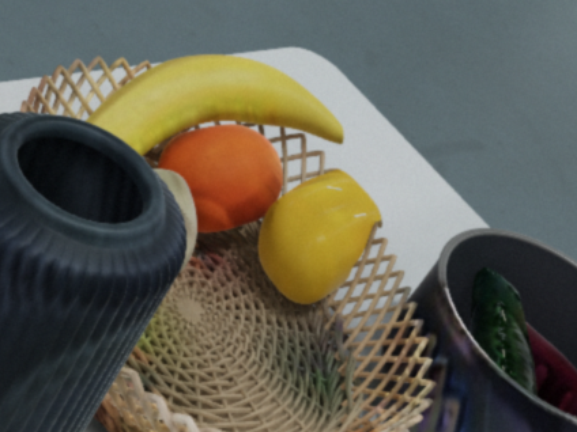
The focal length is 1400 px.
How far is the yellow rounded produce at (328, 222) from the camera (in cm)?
85.9
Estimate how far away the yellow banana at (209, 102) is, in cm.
88.0
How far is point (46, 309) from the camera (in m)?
0.499
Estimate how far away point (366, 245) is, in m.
0.859
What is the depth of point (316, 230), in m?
0.818
